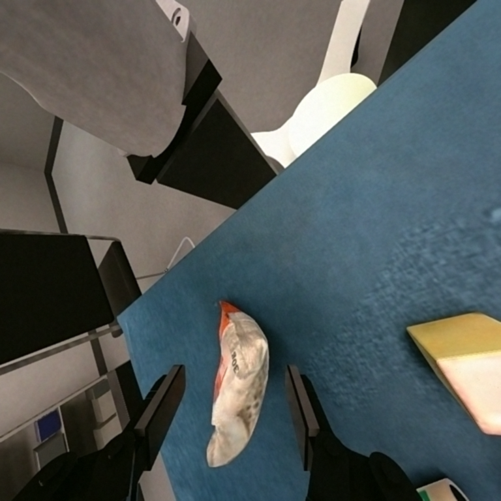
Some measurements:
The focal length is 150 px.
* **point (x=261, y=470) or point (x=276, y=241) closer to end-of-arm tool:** point (x=276, y=241)
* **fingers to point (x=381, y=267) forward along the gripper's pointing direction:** 0.7 centimeters
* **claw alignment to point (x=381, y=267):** 10.7 centimeters to the right, 7.7 centimeters up
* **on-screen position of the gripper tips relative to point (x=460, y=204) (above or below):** below
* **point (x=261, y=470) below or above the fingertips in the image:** below
